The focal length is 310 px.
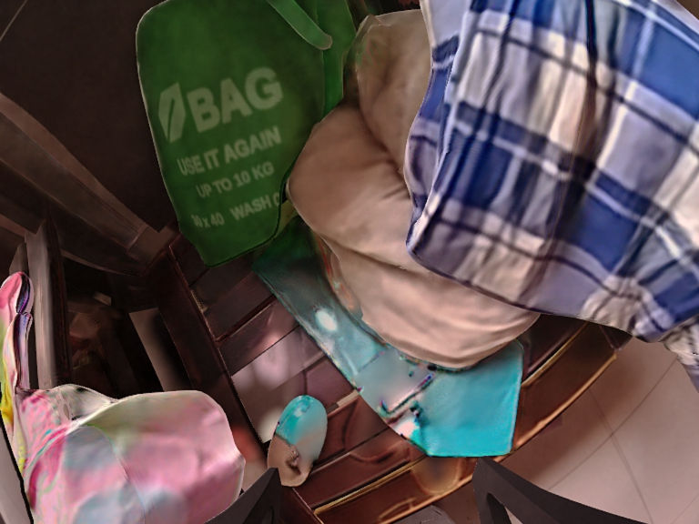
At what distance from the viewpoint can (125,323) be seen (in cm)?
51.3

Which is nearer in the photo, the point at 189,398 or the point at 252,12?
the point at 252,12

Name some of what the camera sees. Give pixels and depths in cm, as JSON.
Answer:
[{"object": "green tote bag", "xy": [260, 75], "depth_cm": 26.2}, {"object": "flat turquoise sheet", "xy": [466, 424], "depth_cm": 28.4}]

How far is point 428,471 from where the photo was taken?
0.290 meters

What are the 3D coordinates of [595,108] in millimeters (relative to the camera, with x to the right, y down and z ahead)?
(154, -96, 134)

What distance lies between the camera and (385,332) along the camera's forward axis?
32.3 cm

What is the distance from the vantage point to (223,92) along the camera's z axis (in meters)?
0.254

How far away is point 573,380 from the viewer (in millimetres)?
269

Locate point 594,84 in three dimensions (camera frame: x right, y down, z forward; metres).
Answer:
(0.149, -0.108, 0.125)

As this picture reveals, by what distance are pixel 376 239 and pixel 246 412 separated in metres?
0.293

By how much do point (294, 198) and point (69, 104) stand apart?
319 millimetres

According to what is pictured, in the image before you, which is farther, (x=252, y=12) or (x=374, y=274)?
(x=374, y=274)

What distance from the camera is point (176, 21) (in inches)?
7.74

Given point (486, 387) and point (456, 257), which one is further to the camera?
point (486, 387)

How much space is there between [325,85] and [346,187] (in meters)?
0.113

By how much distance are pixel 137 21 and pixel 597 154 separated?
1.477ft

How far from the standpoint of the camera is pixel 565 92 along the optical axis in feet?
0.441

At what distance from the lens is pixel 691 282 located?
12.5cm
